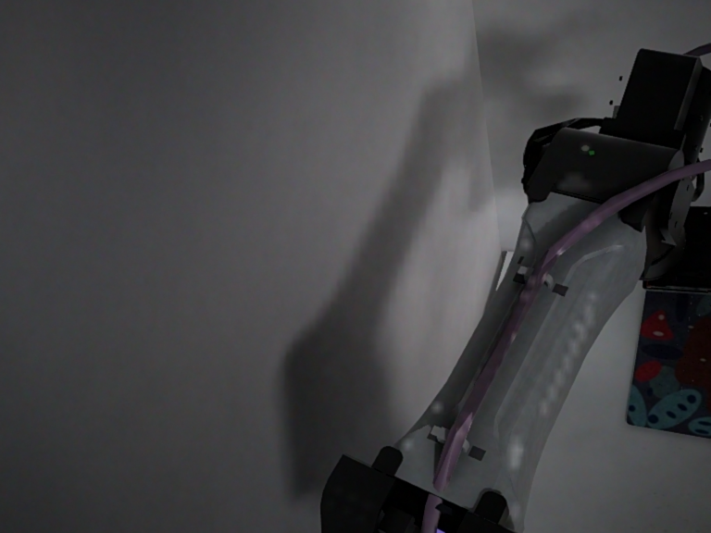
What depth does the camera see the point at column 541, row 378 at?
Answer: 38.7 cm
From where this photo was taken, how far away is the point at column 661, row 143?
Answer: 49.8 cm
If I drew a straight line from the point at column 653, row 330 to the point at column 386, row 466, how long would it be?
Answer: 66.8 cm
distance the point at column 541, row 378 and the point at column 610, row 247
Answer: 8.2 cm
Ranking the point at column 643, row 343 and the point at column 386, row 466 by distance from the camera, which comes out farther?
Answer: the point at column 643, row 343
Which is more close to camera, the point at column 610, row 247 or the point at column 707, row 74?
Answer: the point at column 610, row 247
